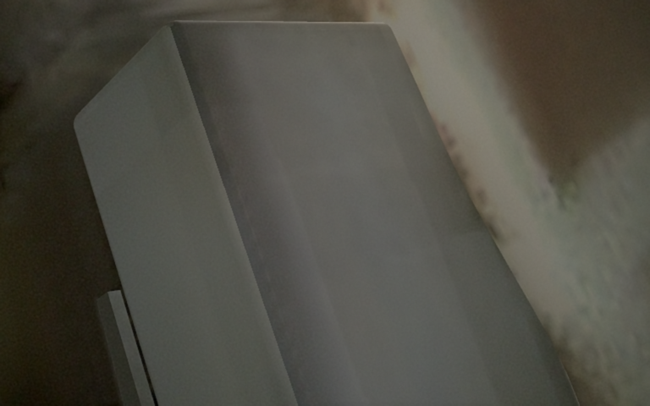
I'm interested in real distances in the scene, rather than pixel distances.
Query: How far is the spot at <412, 117> from the spot at <249, 107>? Roughly is fine.
Result: approx 4 centimetres
Query: Give an estimate of the distance between the spot at <552, 40> and the spot at <261, 184>. Roughly is fine.
Result: 6 centimetres
Query: What's the distance to the spot at <328, 117> from the camera position? Roughly is fine.
Result: The spot at <328, 117> sits about 24 centimetres away.
